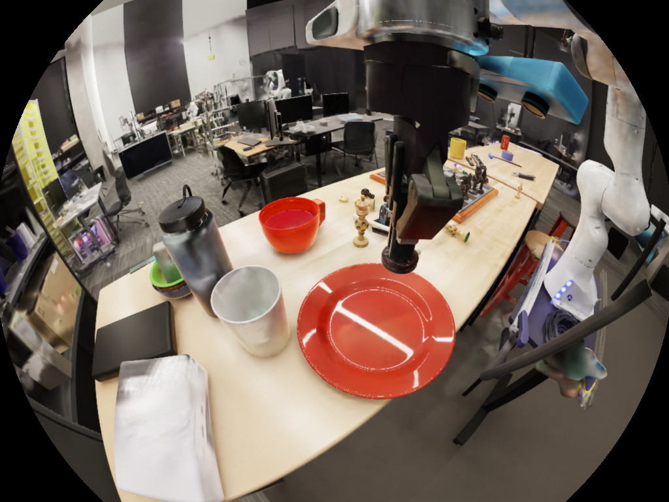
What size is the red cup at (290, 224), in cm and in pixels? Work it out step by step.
Real span: about 12.9 cm
Endpoints: (260, 224), (319, 224)
Span in pixels = 319 - 260 = 59 px
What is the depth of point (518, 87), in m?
0.093
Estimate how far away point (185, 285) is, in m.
0.395
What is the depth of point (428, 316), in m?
0.372
